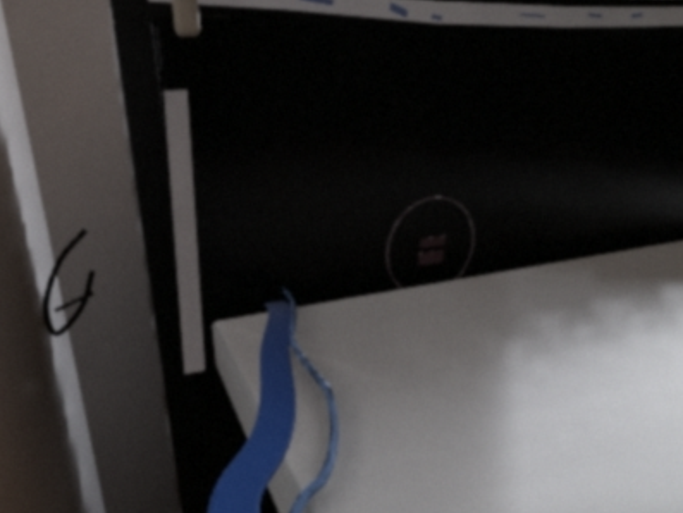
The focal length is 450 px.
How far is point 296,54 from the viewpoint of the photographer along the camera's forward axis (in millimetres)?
203

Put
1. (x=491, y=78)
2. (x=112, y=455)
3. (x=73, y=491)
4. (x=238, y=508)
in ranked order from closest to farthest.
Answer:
(x=238, y=508) < (x=491, y=78) < (x=73, y=491) < (x=112, y=455)

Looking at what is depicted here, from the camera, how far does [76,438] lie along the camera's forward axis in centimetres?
43.3

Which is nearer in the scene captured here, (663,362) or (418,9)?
(663,362)

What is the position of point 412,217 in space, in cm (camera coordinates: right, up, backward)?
(3.5, 2.0, -25.3)

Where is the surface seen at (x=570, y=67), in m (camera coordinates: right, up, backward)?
(0.120, 0.102, -0.275)

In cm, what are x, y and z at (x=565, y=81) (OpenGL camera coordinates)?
(11.8, 9.5, -27.6)

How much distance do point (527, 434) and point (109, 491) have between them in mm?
608

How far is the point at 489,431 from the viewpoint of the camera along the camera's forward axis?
130 mm

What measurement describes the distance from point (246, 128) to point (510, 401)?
0.488 feet

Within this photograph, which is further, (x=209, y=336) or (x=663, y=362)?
(x=209, y=336)

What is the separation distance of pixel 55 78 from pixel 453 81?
0.397m

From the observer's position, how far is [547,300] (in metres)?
0.226

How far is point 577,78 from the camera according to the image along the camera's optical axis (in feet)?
0.916

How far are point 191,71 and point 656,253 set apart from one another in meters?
0.279

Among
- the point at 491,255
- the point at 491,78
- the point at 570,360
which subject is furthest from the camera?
the point at 491,255

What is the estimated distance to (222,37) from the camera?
0.614ft

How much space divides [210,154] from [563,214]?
0.218 meters

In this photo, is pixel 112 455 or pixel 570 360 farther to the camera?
pixel 112 455

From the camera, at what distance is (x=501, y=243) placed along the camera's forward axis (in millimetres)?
285

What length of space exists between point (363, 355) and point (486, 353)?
1.71 inches

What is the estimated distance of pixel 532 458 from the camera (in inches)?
4.73

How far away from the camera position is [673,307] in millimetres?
219
